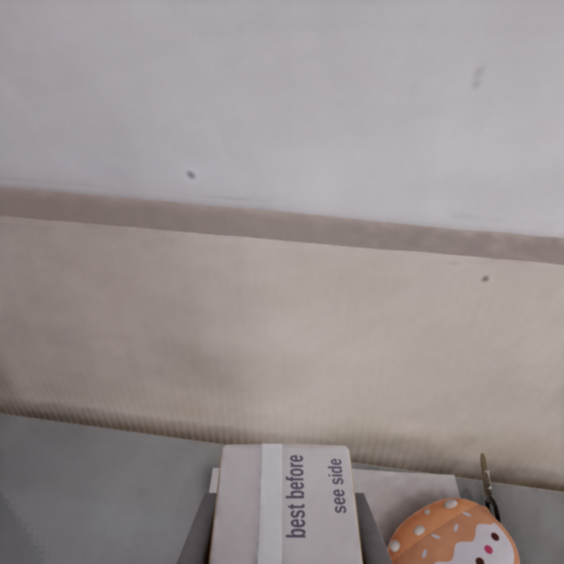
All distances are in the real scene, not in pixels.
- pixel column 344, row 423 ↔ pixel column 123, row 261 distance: 19.6 centimeters.
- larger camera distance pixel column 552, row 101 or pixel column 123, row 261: Pixel column 123, row 261.
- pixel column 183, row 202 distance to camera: 26.9 centimeters.
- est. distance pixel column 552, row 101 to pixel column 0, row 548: 39.9 centimeters.
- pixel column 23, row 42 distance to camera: 22.6 centimeters.
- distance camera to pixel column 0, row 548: 30.3 centimeters.
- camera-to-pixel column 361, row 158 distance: 23.7 centimeters.
